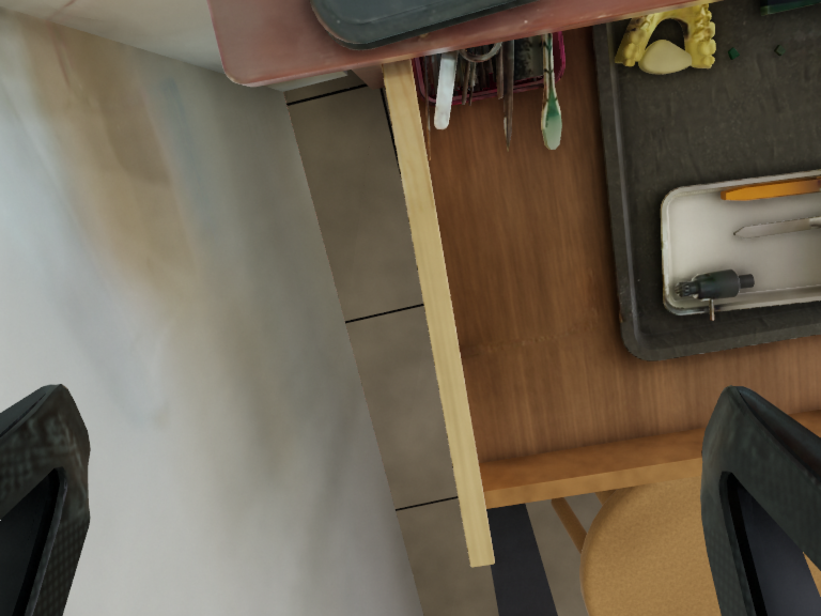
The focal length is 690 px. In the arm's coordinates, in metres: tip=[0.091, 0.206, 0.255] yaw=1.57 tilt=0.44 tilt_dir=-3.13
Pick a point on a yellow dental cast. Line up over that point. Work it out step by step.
Yellow dental cast: pixel (656, 60)
Spot straight below the gripper: (408, 212)
Gap right in the picture ~ 0.167 m
Gap up in the picture ~ 0.089 m
Picture right, in the arm's axes = (cos(yaw), sin(yaw)) = (cos(1.57), sin(1.57)) = (0.001, 1.000)
Picture up, in the arm's axes = (-sin(yaw), cos(yaw)) = (-1.000, 0.001)
Move = gap right * picture right + gap up * picture up = 0.167 * (0.001, 1.000) + 0.089 * (-1.000, 0.001) = (-0.089, 0.167) m
New position = tip + move = (0.091, 0.206) + (-0.089, 0.167) = (0.002, 0.373) m
Length of the move = sqrt((-0.089)**2 + 0.167**2) = 0.189 m
Lined up already (within 0.02 m)? 0.189 >= 0.02, so no
